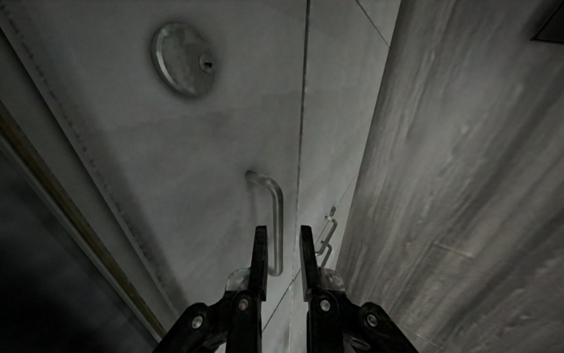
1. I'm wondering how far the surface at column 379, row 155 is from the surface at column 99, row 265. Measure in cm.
86.5 centimetres.
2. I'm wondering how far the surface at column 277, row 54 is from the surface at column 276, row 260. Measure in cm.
16.0 centimetres.
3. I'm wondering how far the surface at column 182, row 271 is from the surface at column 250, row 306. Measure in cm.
5.2 centimetres.
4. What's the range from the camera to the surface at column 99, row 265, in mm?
62 millimetres.
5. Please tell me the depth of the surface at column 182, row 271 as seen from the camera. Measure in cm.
10.3 centimetres.
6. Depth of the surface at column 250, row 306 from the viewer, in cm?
7.7 centimetres.
